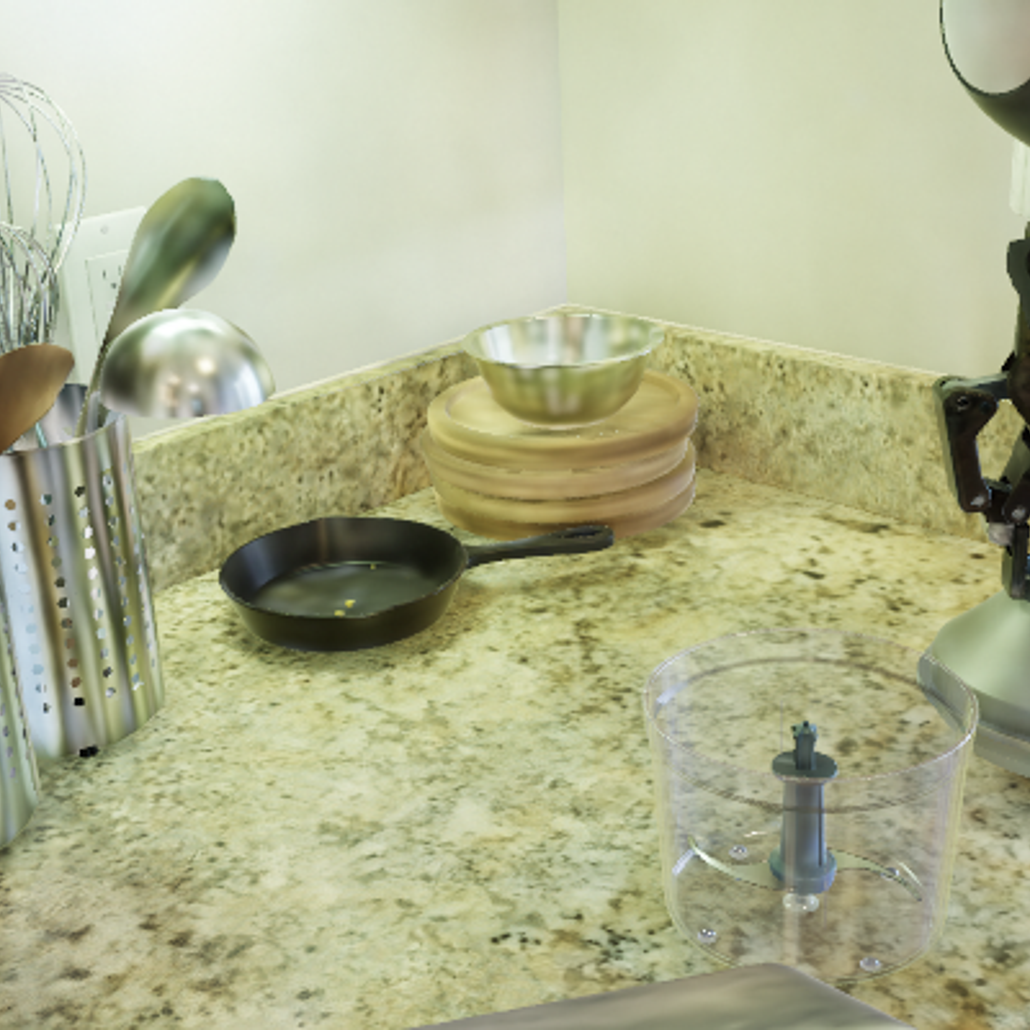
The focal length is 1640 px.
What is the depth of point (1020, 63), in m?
0.547
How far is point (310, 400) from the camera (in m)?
1.148
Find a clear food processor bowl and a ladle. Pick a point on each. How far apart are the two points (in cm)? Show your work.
Clear food processor bowl: at (802, 907), depth ≈ 64.9 cm
Ladle: at (199, 369), depth ≈ 77.8 cm
Offset in the image plane ≈ 33.9 cm
Depth offset = 77.8 - 64.9 = 12.9 cm
Distance = √(offset in the image plane² + depth offset²) = √(33.9² + 12.9²) = 36.3 cm
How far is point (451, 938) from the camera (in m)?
0.721
